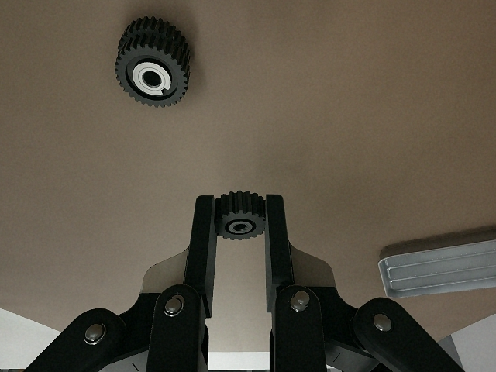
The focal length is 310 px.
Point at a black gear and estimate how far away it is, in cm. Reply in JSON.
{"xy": [146, 55], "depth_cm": 13.5}
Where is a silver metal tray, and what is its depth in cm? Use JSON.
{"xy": [397, 273], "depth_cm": 37.1}
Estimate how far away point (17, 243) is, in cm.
30.9
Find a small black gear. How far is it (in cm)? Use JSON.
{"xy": [234, 207], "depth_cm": 11.2}
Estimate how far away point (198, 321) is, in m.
0.08
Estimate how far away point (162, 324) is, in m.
0.08
